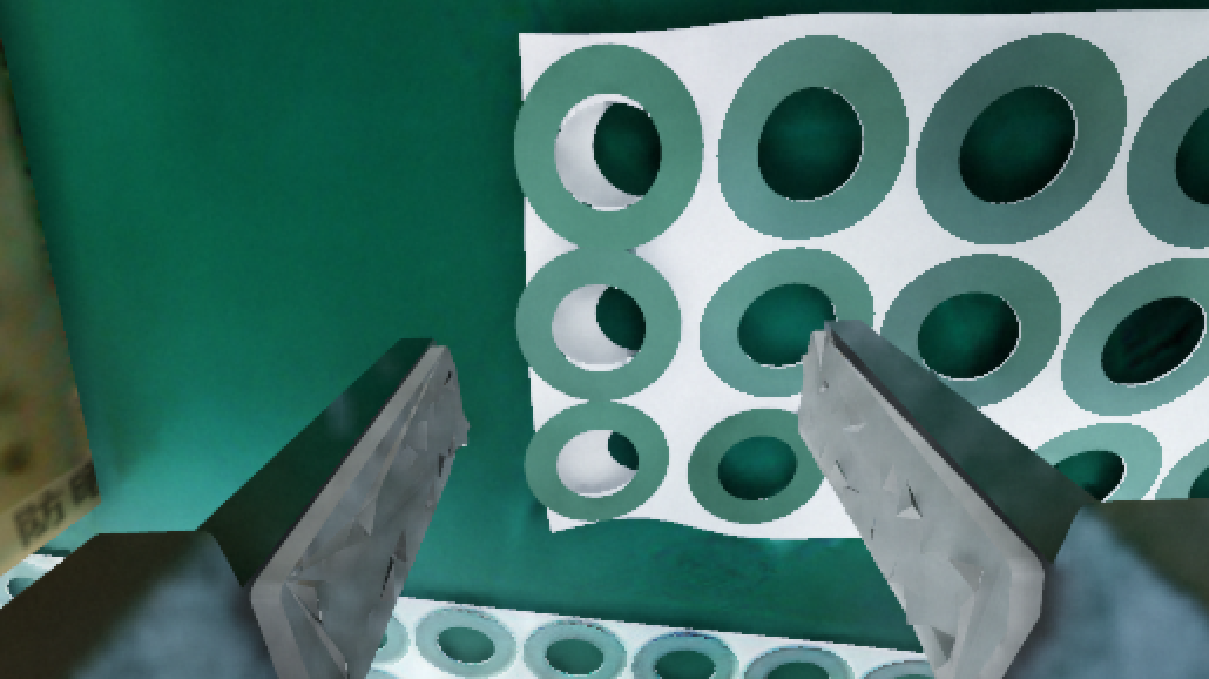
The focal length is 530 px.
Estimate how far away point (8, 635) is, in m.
0.025
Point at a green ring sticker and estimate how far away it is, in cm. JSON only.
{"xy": [588, 386], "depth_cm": 11.0}
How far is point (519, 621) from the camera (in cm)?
15.5
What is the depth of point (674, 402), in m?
0.114
